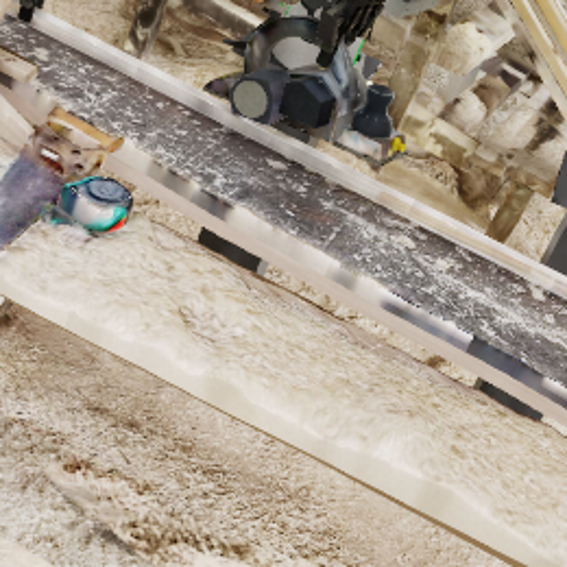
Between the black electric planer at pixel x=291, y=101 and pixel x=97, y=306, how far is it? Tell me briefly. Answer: Approximately 47 centimetres.
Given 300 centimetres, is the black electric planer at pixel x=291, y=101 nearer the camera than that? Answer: yes
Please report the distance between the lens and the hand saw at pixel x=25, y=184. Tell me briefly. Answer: It's roughly 158 centimetres from the lens.
